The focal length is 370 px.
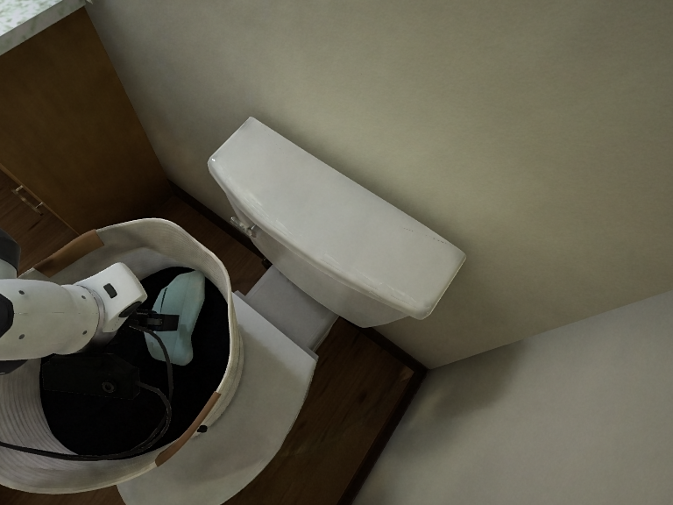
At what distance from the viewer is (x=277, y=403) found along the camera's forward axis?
0.84 meters

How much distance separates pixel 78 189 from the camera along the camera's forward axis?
1075 millimetres

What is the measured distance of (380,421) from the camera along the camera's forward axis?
1.27 meters

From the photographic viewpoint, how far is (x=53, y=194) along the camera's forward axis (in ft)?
3.30

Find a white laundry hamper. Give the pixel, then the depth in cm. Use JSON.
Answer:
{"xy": [95, 251], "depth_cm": 62.4}

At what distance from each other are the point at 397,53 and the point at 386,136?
0.435 feet

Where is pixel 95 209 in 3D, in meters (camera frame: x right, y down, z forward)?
(-0.837, -0.147, 1.184)

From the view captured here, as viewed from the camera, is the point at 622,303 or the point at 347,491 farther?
the point at 347,491

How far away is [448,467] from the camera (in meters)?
0.71

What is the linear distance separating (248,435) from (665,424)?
701 mm

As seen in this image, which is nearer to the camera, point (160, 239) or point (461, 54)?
point (461, 54)

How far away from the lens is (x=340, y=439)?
1229 mm

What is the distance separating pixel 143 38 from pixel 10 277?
0.62m

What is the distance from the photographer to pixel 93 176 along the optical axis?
109.7 cm

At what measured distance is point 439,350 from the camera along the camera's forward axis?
108.9 cm

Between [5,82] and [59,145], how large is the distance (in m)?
0.21

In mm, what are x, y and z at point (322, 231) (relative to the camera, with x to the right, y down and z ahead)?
(-27, -37, 635)

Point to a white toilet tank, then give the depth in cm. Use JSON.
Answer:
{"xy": [308, 222], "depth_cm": 63.9}

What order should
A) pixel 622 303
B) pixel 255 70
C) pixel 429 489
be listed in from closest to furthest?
pixel 622 303 < pixel 255 70 < pixel 429 489
